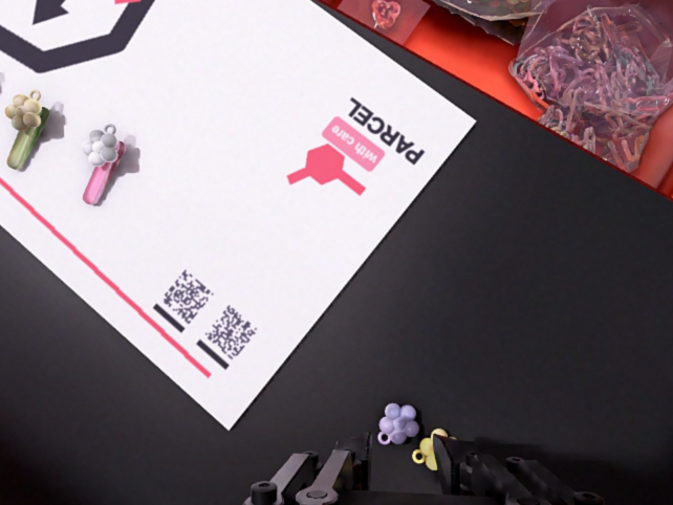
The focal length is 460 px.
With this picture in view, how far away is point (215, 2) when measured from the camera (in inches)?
11.98

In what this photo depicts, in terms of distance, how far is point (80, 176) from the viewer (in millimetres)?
301

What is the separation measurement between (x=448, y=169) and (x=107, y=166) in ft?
0.693

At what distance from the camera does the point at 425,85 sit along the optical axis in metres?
0.286

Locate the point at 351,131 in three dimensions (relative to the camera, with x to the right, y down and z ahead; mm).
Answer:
(10, -76, 287)

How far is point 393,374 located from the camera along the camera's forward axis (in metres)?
0.273

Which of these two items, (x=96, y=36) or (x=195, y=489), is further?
(x=96, y=36)

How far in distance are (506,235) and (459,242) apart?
2.8 cm

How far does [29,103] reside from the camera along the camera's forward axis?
0.288 metres

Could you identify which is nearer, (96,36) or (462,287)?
(462,287)

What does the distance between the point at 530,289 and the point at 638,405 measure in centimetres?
8.7

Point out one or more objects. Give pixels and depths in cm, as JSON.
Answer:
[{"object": "flower charm", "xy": [403, 418], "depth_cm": 26.2}, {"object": "hair clip", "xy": [96, 190], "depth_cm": 29.3}]

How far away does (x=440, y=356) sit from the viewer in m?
0.271

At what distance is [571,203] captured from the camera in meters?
0.273

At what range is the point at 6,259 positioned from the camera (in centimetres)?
30.3

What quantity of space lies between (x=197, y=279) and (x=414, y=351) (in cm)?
13.9

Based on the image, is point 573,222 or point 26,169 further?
point 26,169

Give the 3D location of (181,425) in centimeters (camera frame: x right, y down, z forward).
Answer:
(-9.3, 10.4, 28.2)
